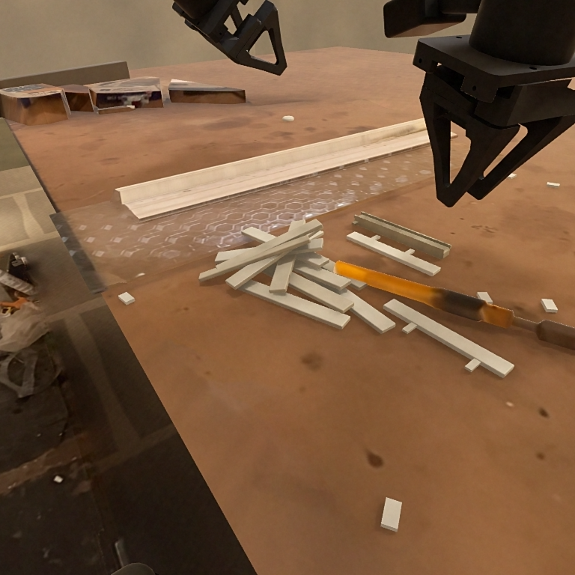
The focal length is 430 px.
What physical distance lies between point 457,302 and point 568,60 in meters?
0.15

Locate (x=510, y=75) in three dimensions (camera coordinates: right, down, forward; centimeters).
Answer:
(11.2, -10.6, 21.6)

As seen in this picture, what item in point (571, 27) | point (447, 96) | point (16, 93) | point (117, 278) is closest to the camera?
point (571, 27)

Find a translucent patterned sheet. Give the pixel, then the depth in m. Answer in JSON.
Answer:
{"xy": [102, 252], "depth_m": 0.361}

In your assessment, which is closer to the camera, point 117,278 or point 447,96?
point 447,96

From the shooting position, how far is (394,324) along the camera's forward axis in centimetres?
27.6

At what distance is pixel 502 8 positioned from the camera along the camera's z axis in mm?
223

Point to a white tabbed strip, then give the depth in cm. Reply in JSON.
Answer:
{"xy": [449, 338], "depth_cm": 26.3}

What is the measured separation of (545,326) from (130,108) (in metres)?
0.81

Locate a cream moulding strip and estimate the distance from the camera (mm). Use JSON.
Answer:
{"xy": [228, 184], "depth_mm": 465}

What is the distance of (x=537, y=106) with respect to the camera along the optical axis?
242 millimetres

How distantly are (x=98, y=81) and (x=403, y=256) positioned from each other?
1016 mm

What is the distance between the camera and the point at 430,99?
0.891 feet

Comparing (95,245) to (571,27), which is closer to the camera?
(571,27)

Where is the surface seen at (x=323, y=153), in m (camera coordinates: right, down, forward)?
(0.044, -0.167, 0.537)

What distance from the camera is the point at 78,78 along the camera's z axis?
1011 mm

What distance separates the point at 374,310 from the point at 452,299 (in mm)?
51

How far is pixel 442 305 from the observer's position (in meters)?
0.29

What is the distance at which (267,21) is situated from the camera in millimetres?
440

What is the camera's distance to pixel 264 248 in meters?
0.33
